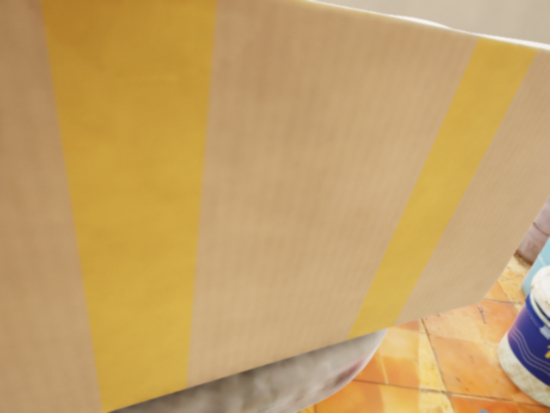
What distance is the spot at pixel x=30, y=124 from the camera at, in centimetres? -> 10.5 centimeters
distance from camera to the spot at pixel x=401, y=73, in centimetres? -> 15.2 centimeters
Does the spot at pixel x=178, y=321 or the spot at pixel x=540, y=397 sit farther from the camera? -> the spot at pixel x=540, y=397
